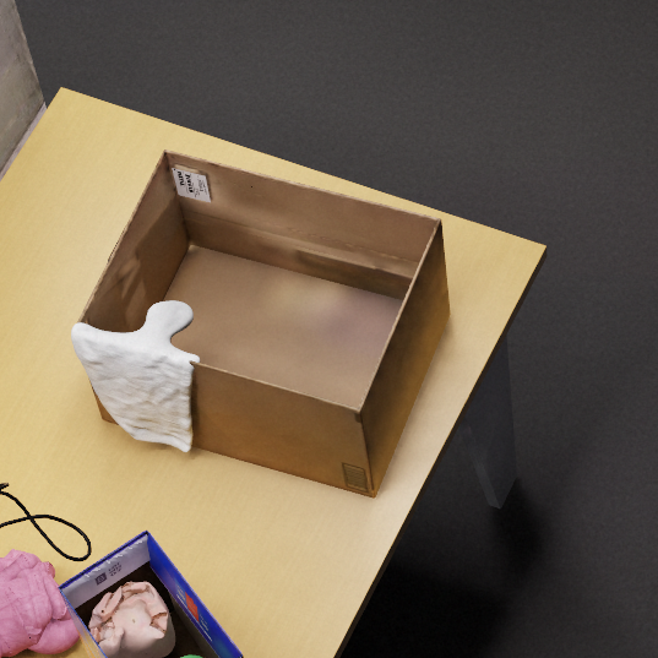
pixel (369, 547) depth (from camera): 14 ft
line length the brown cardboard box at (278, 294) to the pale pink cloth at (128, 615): 2 ft
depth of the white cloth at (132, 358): 14 ft
